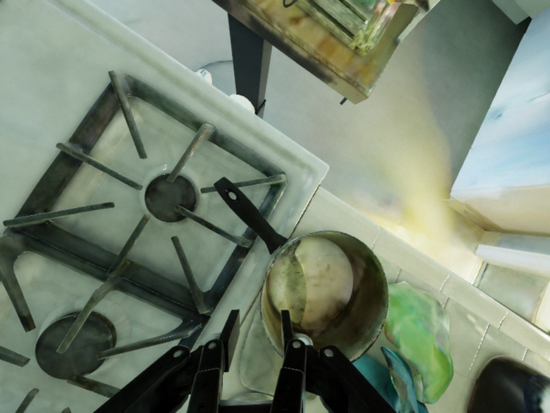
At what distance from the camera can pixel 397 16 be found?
14.35 inches

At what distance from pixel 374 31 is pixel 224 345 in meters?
0.502

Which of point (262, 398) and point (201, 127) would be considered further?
point (262, 398)

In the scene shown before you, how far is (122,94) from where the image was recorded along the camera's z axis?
0.204 m

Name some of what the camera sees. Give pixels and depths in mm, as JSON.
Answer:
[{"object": "burner grate", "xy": [195, 324], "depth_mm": 231}]

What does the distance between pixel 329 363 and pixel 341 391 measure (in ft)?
0.080

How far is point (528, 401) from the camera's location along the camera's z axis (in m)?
0.265

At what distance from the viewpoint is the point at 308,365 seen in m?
0.101

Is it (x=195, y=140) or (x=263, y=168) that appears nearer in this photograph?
(x=195, y=140)

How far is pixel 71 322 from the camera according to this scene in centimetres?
22.7

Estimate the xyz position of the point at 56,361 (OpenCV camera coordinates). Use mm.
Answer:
(-278, 197, 224)

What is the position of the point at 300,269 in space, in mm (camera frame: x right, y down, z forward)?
(37, 91, 255)

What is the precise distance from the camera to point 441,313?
282 mm

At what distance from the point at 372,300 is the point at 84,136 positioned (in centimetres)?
42.0

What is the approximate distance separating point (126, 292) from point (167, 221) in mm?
103

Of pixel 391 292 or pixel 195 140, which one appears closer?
pixel 195 140

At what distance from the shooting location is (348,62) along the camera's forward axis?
1.135 feet

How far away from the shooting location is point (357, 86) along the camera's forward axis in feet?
1.168
